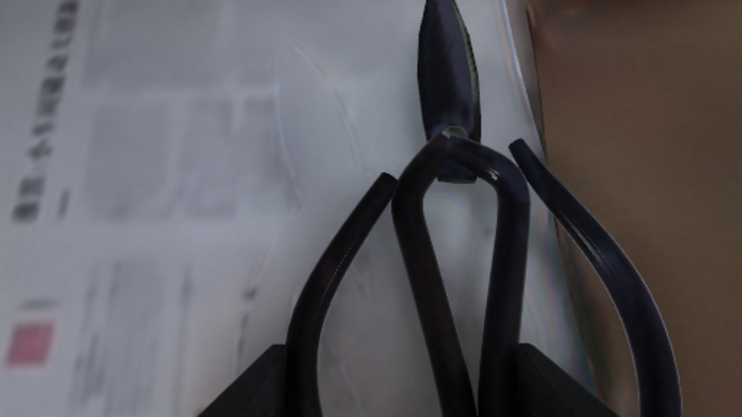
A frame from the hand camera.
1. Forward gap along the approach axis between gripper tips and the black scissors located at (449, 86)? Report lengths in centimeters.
5.6 cm.
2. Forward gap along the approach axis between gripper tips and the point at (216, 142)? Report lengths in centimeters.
8.9 cm.
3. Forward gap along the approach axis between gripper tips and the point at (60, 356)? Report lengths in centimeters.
3.2 cm.
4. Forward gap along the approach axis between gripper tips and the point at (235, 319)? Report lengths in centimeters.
4.0 cm.
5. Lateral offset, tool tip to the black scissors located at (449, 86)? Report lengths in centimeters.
Right: 1.5 cm.
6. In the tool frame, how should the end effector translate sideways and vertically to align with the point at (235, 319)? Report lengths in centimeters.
Left: 5.4 cm, then down: 2.3 cm.
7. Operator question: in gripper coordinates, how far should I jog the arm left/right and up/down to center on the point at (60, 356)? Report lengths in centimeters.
Left: 11.2 cm, then down: 3.3 cm.
